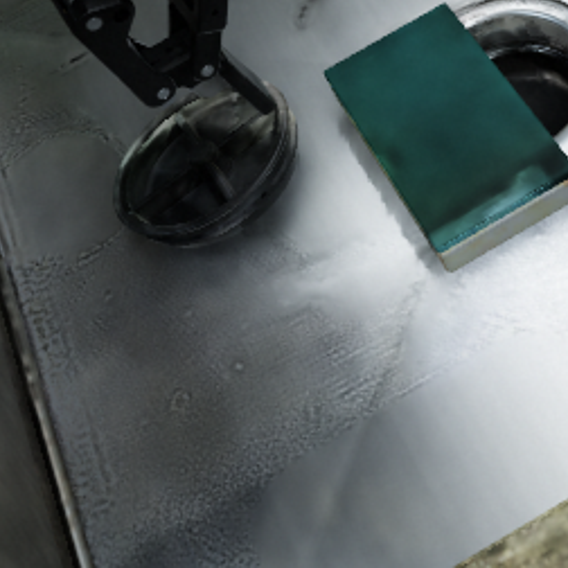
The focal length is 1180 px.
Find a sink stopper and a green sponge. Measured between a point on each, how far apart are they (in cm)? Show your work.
Sink stopper: at (206, 192), depth ≈ 58.9 cm
Green sponge: at (476, 201), depth ≈ 52.2 cm
Gap in the image plane ≈ 13.1 cm
Depth gap = 58.9 - 52.2 = 6.7 cm
Straight-line distance = √(gap in the image plane² + depth gap²) = √(13.1² + 6.7²) = 14.7 cm
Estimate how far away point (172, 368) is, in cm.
54.8
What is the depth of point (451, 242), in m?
0.516
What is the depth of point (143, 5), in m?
0.698
